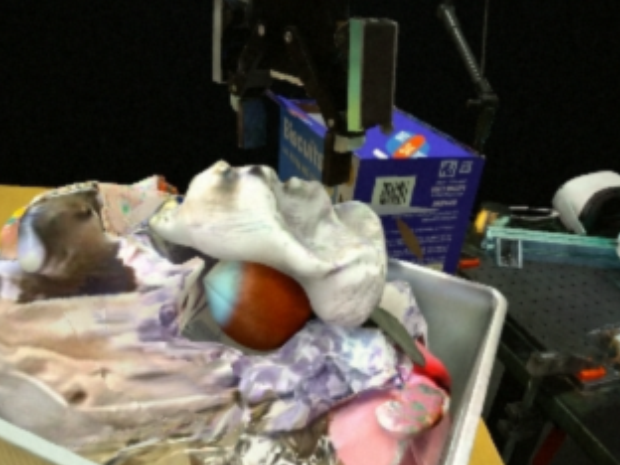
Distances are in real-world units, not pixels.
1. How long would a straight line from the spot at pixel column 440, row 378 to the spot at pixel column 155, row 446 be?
about 211 millimetres
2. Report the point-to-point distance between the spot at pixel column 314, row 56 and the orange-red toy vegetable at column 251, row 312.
about 171 millimetres
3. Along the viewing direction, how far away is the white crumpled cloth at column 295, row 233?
about 369 millimetres
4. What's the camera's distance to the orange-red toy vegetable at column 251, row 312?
about 346 millimetres
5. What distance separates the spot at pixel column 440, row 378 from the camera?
about 381 millimetres
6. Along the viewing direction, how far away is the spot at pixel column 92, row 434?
about 339 millimetres
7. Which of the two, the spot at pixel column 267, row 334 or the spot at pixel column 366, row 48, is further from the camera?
the spot at pixel column 267, row 334
